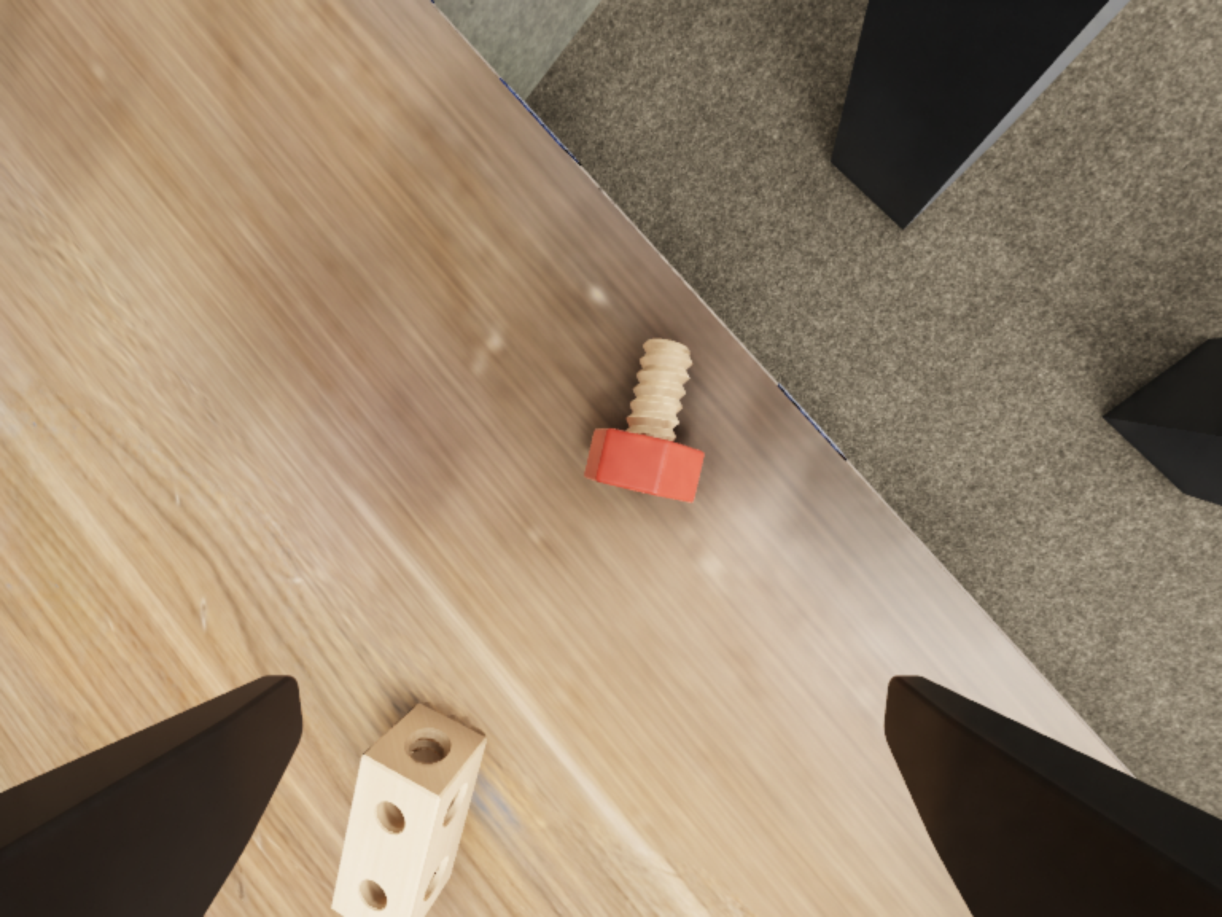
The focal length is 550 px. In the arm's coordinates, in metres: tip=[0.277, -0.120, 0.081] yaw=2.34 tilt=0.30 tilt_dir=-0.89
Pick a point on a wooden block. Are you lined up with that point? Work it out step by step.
Wooden block: pixel (422, 784)
Where the gripper would land: (675, 558)
Gap right in the picture: about -0.064 m
Gap up in the picture: about -0.063 m
Picture right, in the arm's axes = (cos(yaw), sin(yaw)) = (cos(2.34), sin(2.34)) = (-0.696, 0.718)
Picture up, in the arm's axes = (-sin(yaw), cos(yaw)) = (-0.718, -0.696)
Move = gap right * picture right + gap up * picture up = -0.064 * (-0.696, 0.718) + (-0.063) * (-0.718, -0.696) = (0.090, -0.002) m
Target = tip + move = (0.277, -0.120) + (0.090, -0.002) = (0.367, -0.122) m
Distance to move = sqrt(0.090^2 + (-0.002)^2) = 0.090 m
Lined up (within 0.02 m)? 0.090 >= 0.02, so no
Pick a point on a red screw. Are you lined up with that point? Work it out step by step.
Red screw: pixel (648, 444)
Where the gripper would land: (675, 558)
Gap right in the picture: about -0.002 m
Gap up in the picture: about 0.034 m
Picture right, in the arm's axes = (cos(yaw), sin(yaw)) = (cos(2.34), sin(2.34)) = (-0.696, 0.718)
Picture up, in the arm's axes = (-sin(yaw), cos(yaw)) = (-0.718, -0.696)
Move = gap right * picture right + gap up * picture up = -0.002 * (-0.696, 0.718) + 0.034 * (-0.718, -0.696) = (-0.023, -0.025) m
Target = tip + move = (0.277, -0.120) + (-0.023, -0.025) = (0.254, -0.145) m
Distance to move = sqrt((-0.023)^2 + (-0.025)^2) = 0.034 m
Lined up (within 0.02 m)? 0.034 >= 0.02, so no
